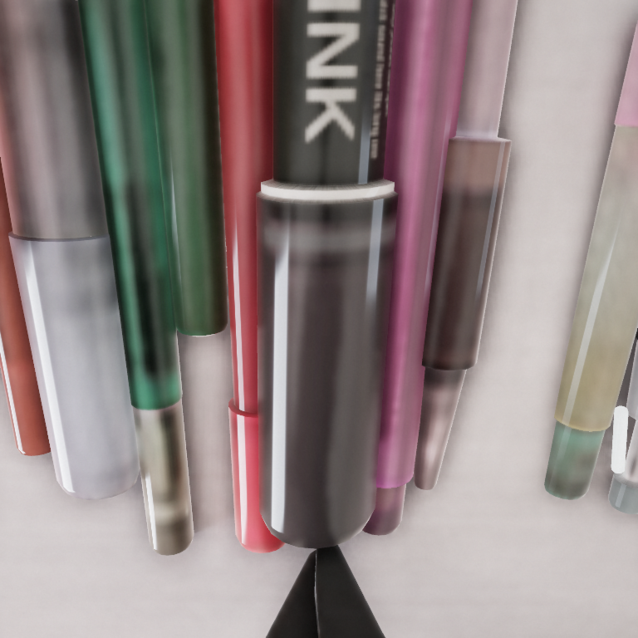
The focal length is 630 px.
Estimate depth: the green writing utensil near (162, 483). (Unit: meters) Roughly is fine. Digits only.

0.10

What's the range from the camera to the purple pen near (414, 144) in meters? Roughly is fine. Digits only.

0.08

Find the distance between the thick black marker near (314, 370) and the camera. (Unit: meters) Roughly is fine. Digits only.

0.08

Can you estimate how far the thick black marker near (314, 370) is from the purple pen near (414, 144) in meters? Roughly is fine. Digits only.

0.03

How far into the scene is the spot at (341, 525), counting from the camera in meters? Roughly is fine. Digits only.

0.09

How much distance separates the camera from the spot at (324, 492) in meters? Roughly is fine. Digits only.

0.09

